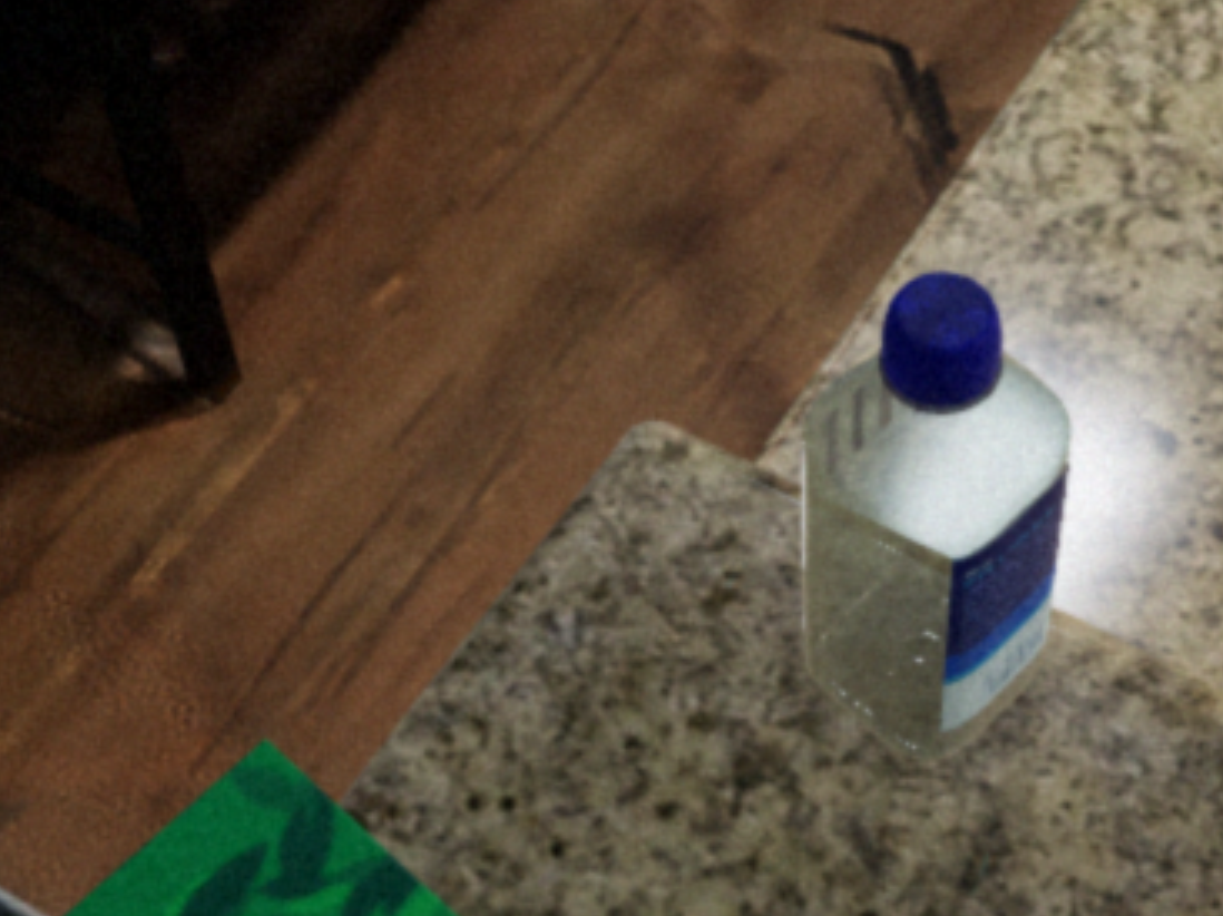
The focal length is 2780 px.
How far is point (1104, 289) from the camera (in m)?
1.073
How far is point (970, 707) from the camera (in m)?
0.806
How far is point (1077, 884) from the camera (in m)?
0.806
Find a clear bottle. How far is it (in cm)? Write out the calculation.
Pixel: (920, 563)
Opposite edges: (802, 537), (1055, 565)
Span in pixels = √((1055 - 802)² + (565 - 537)²) = 255 px
Real span ≈ 7.2 cm
Depth = focal length · real span / span in pixels = 2780 · 7.2 / 255 = 78.5 cm
